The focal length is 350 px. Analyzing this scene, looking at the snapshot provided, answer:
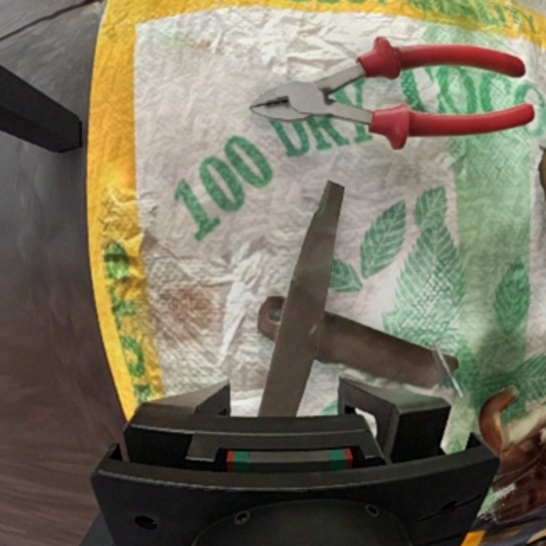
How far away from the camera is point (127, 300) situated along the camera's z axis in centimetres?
20.3

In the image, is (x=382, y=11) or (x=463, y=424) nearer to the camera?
(x=382, y=11)

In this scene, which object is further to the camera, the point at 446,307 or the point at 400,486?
the point at 446,307

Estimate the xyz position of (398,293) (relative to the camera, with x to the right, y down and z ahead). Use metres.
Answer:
(0.079, 0.014, 0.208)

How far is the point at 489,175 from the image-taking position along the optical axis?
0.200 m

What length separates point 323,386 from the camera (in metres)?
0.212

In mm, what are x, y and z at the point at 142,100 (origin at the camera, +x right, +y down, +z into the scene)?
(-81, -106, 185)

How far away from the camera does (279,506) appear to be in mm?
63

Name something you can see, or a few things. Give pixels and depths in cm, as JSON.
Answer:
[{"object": "red handled cutting pliers", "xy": [400, 122], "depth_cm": 16.9}, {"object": "long flat file", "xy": [293, 373], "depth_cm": 19.9}, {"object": "short flat metal bar", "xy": [341, 335], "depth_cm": 20.2}]

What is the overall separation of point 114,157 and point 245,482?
0.198m

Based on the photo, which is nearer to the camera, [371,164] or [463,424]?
[371,164]

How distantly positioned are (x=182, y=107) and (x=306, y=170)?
0.084 m

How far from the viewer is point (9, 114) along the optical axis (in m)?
0.289

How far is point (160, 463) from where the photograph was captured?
84 millimetres

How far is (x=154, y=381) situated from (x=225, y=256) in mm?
94

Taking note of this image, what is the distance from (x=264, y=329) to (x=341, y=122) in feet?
0.433

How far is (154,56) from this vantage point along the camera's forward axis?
177mm

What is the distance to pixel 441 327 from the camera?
21.1 centimetres
